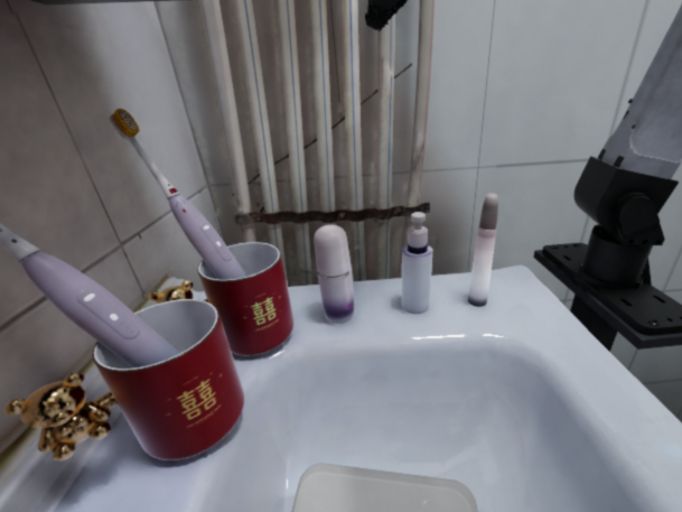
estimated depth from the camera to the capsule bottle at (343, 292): 0.375 meters.
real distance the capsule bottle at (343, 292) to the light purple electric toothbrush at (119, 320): 0.204 meters.
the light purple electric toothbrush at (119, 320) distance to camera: 0.246 meters.
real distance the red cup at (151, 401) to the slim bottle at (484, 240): 0.336 meters.
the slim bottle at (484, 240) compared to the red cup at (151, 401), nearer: The red cup.
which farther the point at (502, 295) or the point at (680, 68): The point at (502, 295).
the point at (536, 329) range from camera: 0.347 meters.
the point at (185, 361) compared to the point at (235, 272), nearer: The point at (185, 361).
